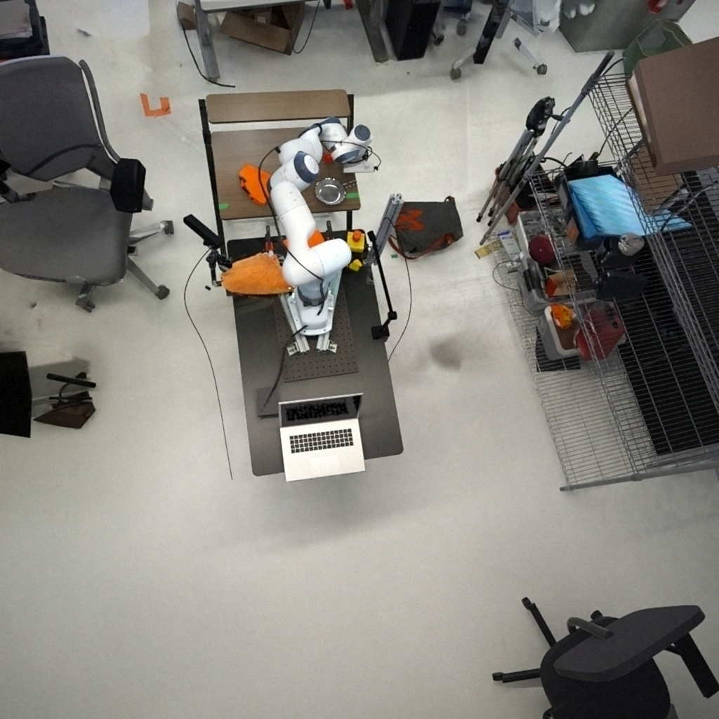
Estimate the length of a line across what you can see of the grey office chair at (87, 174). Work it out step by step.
Physical size ≈ 119.3 cm
Edges: (87, 64), (87, 311)
Apparent size = 311 - 64 = 247 px
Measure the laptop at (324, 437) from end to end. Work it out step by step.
Physical size ≈ 30.7 cm
Edges: (281, 442), (360, 433)
Apparent size = √((360 - 281)² + (442 - 433)²) = 80 px
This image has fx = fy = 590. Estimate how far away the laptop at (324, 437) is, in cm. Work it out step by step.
Depth = focal length × physical size / apparent size = 590 × 30.7 / 80 = 226.4 cm
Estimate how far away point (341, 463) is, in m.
2.26
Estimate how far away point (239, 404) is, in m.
3.03
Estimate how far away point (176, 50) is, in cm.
362.0
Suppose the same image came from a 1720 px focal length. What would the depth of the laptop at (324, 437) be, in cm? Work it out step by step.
Depth = focal length × physical size / apparent size = 1720 × 30.7 / 80 = 660.0 cm
